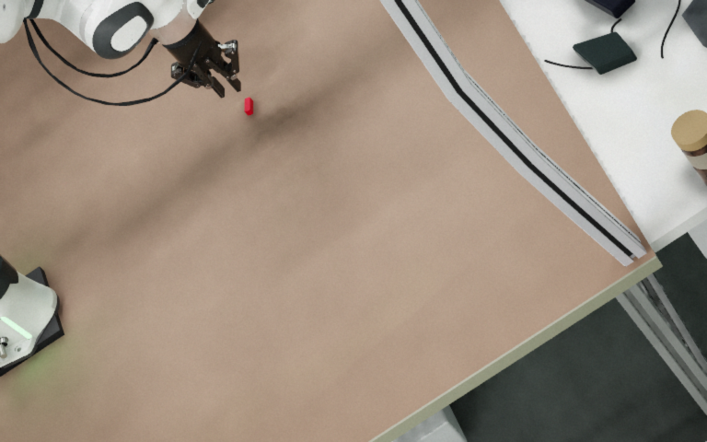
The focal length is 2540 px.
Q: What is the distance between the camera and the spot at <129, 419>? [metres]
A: 4.24
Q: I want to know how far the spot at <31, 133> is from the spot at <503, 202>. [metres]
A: 1.10
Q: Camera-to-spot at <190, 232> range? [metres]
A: 4.42
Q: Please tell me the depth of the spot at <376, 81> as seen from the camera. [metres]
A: 4.40
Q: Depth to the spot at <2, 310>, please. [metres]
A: 4.38
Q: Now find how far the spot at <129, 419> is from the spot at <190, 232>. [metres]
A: 0.37
